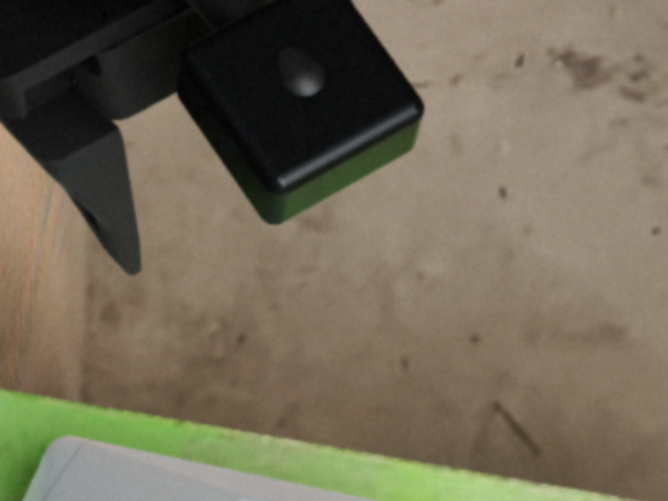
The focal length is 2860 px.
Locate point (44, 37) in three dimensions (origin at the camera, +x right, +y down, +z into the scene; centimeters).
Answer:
(-6.9, -5.0, 68.0)

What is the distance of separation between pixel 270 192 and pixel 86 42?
0.075 metres

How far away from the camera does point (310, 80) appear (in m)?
0.636

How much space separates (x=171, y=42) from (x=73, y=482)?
213mm

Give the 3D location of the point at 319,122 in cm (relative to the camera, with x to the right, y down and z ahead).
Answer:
(-0.3, -2.8, 63.4)

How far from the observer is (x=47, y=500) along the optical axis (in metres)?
0.864

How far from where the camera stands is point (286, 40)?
64.1 cm

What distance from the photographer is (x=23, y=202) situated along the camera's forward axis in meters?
1.670

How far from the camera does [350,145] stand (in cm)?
63.3

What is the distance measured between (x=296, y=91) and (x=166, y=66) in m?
0.069

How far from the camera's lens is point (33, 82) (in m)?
0.676

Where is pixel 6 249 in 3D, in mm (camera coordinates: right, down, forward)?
(-187, 0, 1637)

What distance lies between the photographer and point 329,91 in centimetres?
63.7

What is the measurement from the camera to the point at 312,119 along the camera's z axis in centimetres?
63.4

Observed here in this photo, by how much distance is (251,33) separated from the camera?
64.1cm
